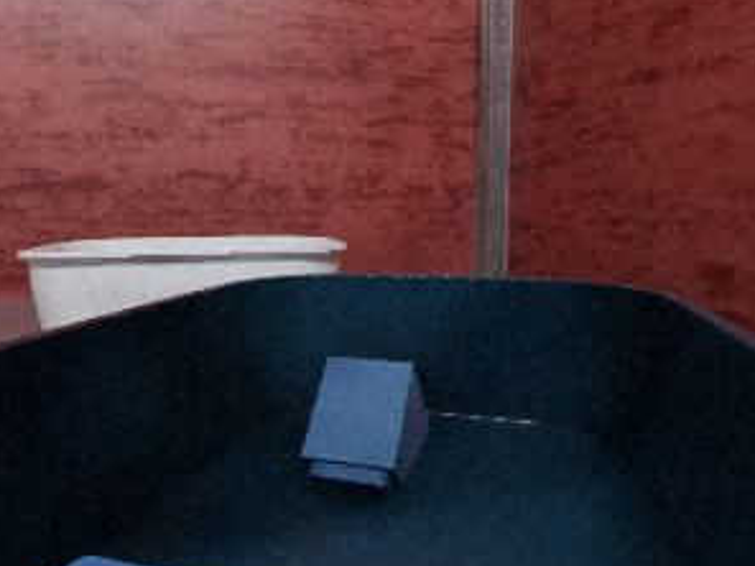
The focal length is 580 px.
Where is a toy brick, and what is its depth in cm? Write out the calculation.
Pixel: (376, 437)
Edge pixels: (357, 491), (377, 359)
Apparent size = sqrt((377 - 357)^2 + (491 - 359)^2) = 134 px
True size ≈ 4.5 cm
Distance from the camera = focal length * true size / apparent size = 580 * 4.5 / 134 = 19.5 cm
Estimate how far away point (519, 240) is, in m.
0.776
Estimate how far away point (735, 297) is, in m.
0.486
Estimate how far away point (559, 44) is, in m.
0.675
